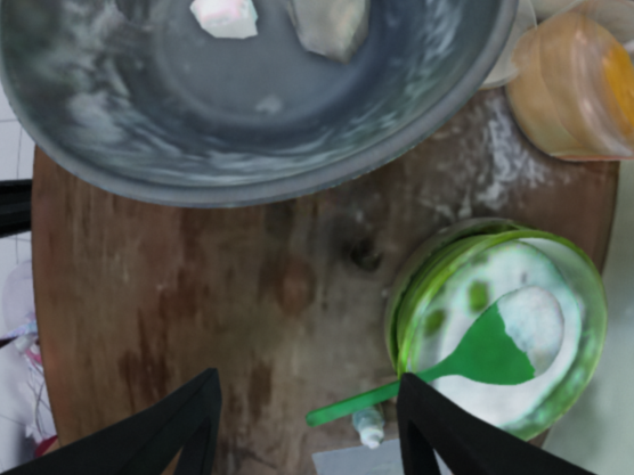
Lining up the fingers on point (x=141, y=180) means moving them 0.05 meters left and 0.06 meters up.
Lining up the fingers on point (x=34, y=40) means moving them 0.12 meters left and 0.12 meters up.
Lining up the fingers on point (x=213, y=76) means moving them 0.05 meters left and 0.10 meters up.
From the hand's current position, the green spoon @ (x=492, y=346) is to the right.
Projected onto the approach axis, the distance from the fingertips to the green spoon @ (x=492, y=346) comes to 0.10 meters.
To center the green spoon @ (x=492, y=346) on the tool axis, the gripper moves 0.12 meters right and 0.06 meters down.
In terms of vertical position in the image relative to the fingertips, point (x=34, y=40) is further up.
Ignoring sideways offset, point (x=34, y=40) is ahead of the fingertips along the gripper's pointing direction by 0.05 meters.
